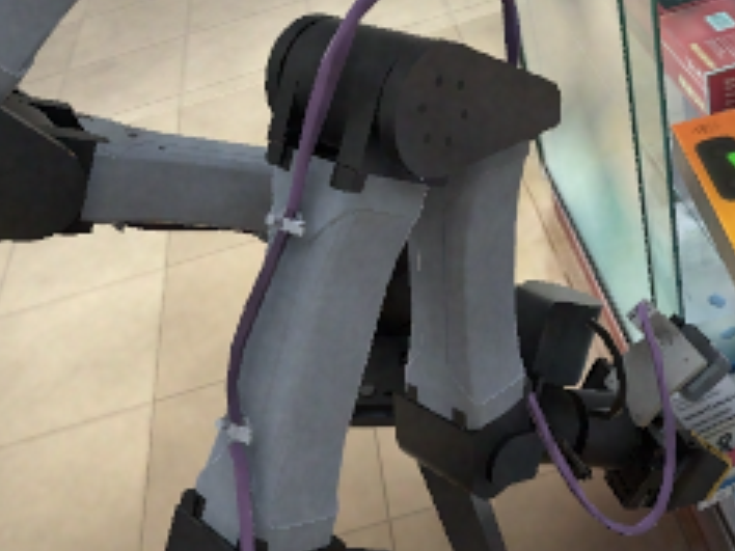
The glass panel at 655,154 sits 803 millimetres from the camera.
Looking through the camera, the surface at 232,119 is about 2164 millimetres away.
A straight line from the glass panel at 655,154 to the surface at 390,487 would be 651 millimetres long.
In this image, the depth of the surface at 163,465 is roughly 1419 millimetres.
Seen from the camera, the surface at 297,194 lies at a depth of 424 millimetres.
Measured from the camera, the surface at 705,163 is 765 millimetres away.
The depth at the surface at 390,487 is 1265 millimetres.
